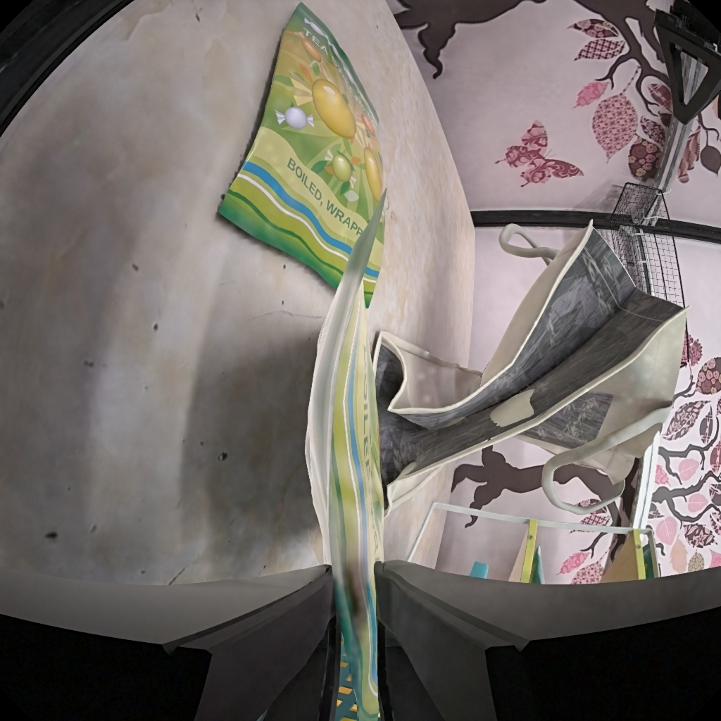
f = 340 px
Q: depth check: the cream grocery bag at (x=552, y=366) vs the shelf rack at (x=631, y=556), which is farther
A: shelf rack
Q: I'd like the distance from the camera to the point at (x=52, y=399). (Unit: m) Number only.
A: 0.066
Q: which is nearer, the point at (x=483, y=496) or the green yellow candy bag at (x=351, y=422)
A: green yellow candy bag at (x=351, y=422)
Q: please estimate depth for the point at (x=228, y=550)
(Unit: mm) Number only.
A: 127
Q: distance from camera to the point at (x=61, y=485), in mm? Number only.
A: 66
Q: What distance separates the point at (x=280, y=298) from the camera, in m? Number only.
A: 0.155
